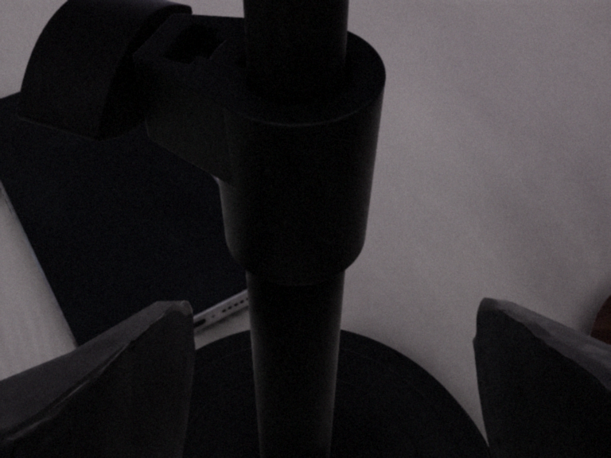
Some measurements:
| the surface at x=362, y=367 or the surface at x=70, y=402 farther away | the surface at x=362, y=367 |
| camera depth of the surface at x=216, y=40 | 0.09 m |
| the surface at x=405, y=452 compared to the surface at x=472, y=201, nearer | the surface at x=405, y=452 |
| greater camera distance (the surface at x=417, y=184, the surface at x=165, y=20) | the surface at x=417, y=184 |
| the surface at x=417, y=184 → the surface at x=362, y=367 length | 0.10 m |
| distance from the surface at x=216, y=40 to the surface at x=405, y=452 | 0.13 m |
